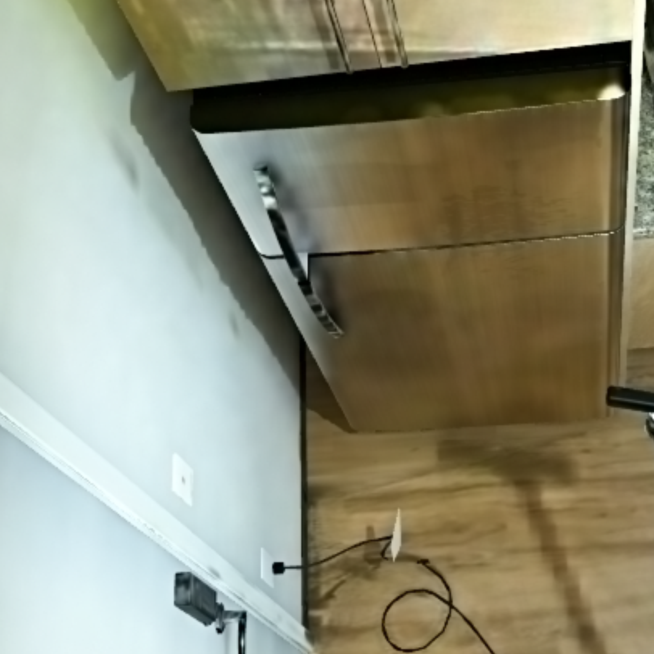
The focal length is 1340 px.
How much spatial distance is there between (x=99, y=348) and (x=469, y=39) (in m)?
0.79

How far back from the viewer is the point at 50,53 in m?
2.12

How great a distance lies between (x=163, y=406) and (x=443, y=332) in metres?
0.81

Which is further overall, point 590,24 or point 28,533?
point 590,24

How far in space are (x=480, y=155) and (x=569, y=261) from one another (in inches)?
19.53

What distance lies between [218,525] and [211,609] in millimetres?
269

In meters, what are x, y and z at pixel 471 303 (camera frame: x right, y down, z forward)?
(0.320, -0.052, 2.952)

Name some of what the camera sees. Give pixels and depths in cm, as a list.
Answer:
- fridge door (385,368): 332.7 cm

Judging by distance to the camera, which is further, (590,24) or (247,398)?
(247,398)

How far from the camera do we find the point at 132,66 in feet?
8.36

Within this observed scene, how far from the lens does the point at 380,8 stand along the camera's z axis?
2.09 meters

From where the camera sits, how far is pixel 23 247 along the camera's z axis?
6.381 ft

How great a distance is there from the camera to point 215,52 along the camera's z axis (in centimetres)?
219.3

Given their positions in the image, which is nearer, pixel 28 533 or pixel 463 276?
pixel 28 533

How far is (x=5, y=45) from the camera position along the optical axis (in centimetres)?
194.2

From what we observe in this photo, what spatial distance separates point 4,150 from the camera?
6.249ft

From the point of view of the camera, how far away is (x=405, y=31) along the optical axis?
7.030ft

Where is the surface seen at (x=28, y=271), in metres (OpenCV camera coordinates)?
(-0.432, -0.081, 1.955)
